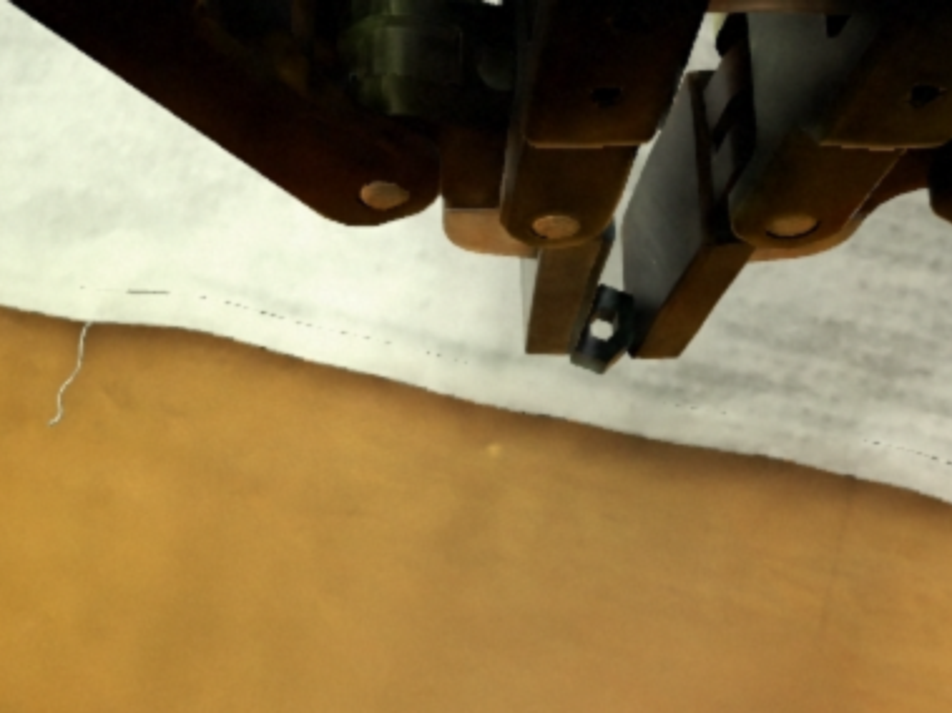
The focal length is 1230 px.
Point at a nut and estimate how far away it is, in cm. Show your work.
Position in the image: (614, 300)
Opposite edges: (593, 371), (623, 291)
Size in pixels = √((623 − 593)² + (371 − 291)²) = 85 px
Physical size ≈ 1.2 cm
Depth = focal length × physical size / size in pixels = 1230 × 1.2 / 85 = 17.4 cm
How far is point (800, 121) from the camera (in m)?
0.11
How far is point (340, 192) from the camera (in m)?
0.12
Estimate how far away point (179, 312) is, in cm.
24.4
